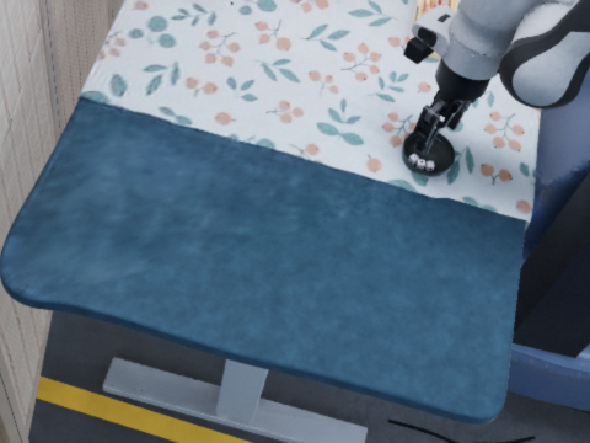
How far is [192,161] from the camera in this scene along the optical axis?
4.498ft

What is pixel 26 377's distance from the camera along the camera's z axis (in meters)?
1.764

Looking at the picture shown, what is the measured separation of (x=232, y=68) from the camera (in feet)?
4.848

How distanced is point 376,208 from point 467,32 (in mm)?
310

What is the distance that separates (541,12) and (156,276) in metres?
0.609

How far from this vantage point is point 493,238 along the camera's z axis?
4.520 ft

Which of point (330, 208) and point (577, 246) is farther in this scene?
point (577, 246)

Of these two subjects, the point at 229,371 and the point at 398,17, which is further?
the point at 229,371

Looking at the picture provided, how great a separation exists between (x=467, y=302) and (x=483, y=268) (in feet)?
0.211

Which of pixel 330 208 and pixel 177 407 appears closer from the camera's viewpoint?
pixel 330 208

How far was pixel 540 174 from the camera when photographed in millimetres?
1711

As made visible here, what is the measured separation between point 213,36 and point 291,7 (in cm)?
15.4

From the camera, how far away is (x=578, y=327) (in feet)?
5.553

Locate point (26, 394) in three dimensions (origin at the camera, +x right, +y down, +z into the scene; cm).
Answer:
(-51.5, 33.1, 178.1)

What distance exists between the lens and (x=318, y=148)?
1418 mm

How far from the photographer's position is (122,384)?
1925 millimetres

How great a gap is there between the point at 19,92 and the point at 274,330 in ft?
1.850

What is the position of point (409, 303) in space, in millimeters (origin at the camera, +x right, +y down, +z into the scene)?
(163, 116, 1297)

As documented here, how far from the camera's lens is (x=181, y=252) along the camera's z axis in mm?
1287

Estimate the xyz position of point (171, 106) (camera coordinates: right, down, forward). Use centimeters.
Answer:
(-18.9, -17.6, 141.9)

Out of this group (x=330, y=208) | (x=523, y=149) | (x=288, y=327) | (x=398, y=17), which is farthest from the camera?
(x=398, y=17)

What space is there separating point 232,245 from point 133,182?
0.174m

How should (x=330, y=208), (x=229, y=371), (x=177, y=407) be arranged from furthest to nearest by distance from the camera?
(x=177, y=407) → (x=229, y=371) → (x=330, y=208)
